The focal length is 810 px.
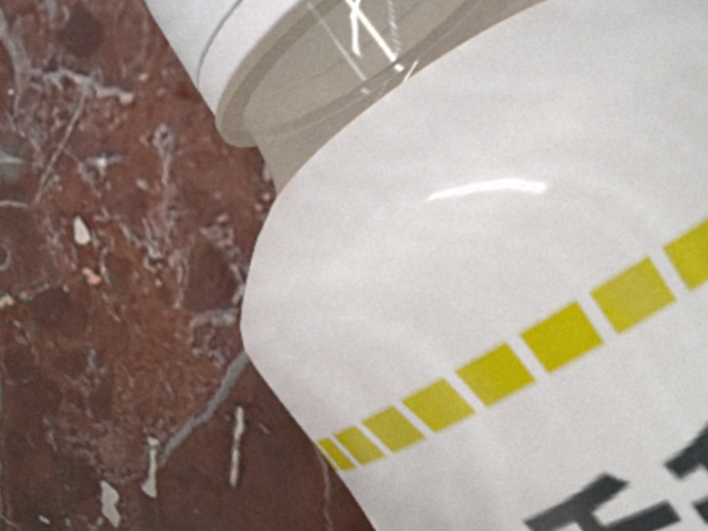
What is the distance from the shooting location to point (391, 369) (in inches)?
2.58

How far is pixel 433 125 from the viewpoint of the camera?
62 mm

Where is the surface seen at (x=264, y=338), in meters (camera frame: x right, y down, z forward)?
(-0.008, 0.007, 0.074)

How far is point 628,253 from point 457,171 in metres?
0.013

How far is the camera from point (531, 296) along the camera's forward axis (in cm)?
6.0

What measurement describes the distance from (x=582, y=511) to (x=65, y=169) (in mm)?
119

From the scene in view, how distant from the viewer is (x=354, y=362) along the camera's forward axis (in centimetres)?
6.7

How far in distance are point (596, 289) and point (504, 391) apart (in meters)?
0.010

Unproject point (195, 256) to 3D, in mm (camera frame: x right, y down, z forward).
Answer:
(-29, -2, 143)

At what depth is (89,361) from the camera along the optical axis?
0.159 m

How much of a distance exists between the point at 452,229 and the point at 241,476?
0.335ft

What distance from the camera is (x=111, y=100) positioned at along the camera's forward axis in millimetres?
143

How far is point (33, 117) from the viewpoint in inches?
5.98

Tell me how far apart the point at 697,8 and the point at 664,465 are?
0.035m

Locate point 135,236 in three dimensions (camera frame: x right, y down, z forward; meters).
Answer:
(-0.041, -0.006, 0.148)

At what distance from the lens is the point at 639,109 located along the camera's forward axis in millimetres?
59

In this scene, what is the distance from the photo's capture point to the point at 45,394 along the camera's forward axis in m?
0.165
